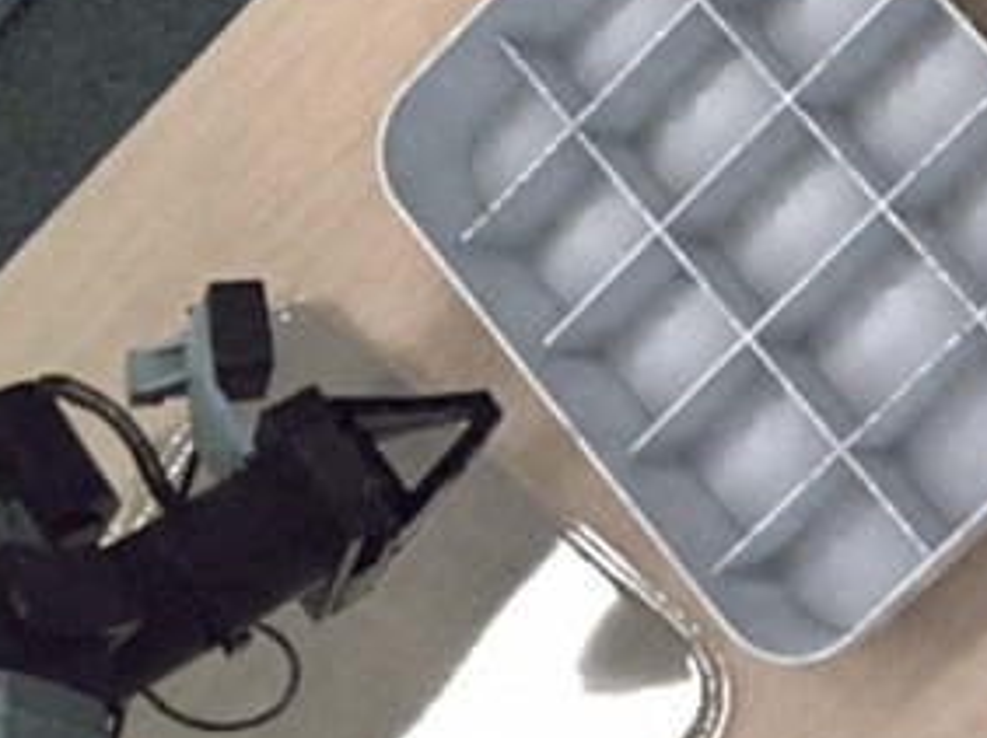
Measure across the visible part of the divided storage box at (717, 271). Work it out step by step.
Real span ≈ 24.4 cm
Opposite edges: (560, 419), (979, 26)
Span in pixels = √((979 − 560)² + (419 − 26)²) = 574 px
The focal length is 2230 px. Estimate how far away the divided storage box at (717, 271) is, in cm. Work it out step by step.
Distance = focal length × real span / span in pixels = 2230 × 24.4 / 574 = 94.8 cm
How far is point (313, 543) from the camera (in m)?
0.885
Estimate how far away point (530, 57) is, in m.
0.991
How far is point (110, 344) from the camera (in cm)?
110.7
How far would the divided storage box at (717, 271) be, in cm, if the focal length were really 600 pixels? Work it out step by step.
Distance = focal length × real span / span in pixels = 600 × 24.4 / 574 = 25.5 cm
